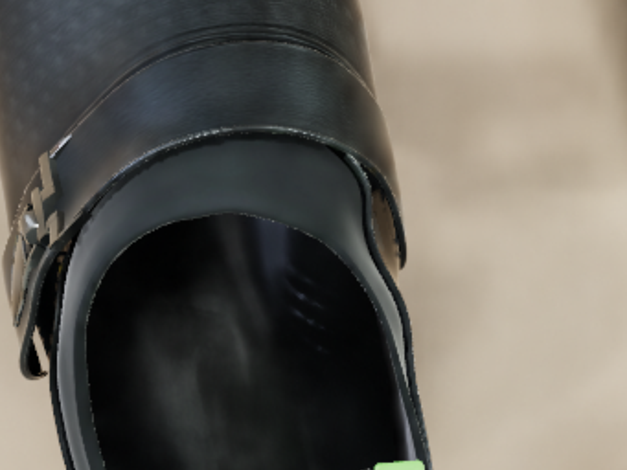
From where the picture was taken, pixel column 120, row 33 is about 20 centimetres away.
The segment joining pixel column 576, row 324 and pixel column 556, row 289 has a length of 1 centimetre.
Pixel column 576, row 324 lies at roughly 28 centimetres from the camera.
Straight-line distance, pixel column 510, row 217 to pixel column 416, row 441: 10 centimetres.
From where the picture was taken, pixel column 556, row 289 is about 28 centimetres away.
The distance between the lens and pixel column 493, row 59 is 27 centimetres.
